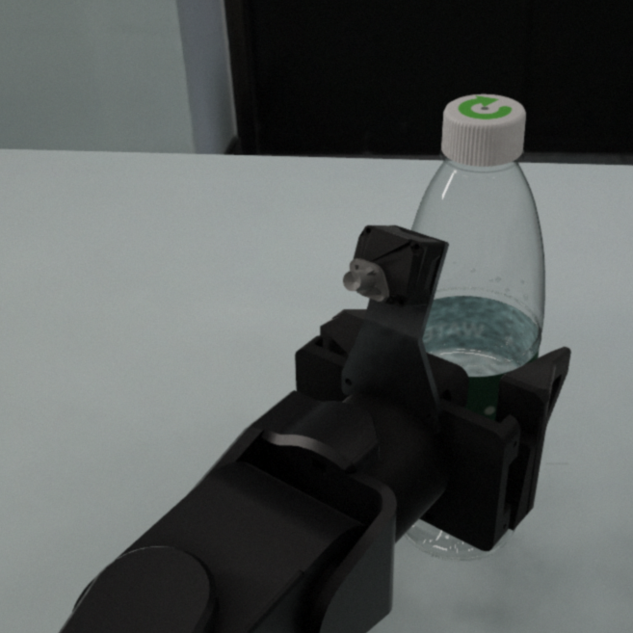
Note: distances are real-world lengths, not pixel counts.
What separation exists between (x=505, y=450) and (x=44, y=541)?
263mm

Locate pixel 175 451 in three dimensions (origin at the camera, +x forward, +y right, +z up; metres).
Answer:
(0.583, -0.082, -0.079)

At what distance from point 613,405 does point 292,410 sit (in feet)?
0.881

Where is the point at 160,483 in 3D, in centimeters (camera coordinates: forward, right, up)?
(56.0, -8.8, -9.4)

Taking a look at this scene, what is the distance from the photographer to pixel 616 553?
19.78 inches

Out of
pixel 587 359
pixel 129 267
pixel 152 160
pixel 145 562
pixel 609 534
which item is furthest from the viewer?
pixel 152 160

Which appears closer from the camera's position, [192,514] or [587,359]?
[192,514]

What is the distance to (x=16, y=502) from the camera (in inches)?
21.69

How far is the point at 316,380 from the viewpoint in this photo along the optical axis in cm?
44.0

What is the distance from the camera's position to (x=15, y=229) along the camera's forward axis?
2.757ft

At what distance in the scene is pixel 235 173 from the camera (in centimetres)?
91.3

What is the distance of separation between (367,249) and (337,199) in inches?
19.21

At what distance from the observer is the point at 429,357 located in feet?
1.402

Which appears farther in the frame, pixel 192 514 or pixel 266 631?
pixel 192 514

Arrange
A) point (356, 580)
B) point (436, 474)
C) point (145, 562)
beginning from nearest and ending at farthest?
1. point (145, 562)
2. point (356, 580)
3. point (436, 474)

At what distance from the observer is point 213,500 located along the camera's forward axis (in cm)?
36.5

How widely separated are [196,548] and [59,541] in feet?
0.666

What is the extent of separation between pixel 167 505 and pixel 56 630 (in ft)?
0.314

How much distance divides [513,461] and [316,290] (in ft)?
1.081

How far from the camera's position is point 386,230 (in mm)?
373

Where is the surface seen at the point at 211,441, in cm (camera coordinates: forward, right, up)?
(58.9, -6.2, -7.4)

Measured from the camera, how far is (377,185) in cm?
87.5

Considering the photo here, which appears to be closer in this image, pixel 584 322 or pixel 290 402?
pixel 290 402
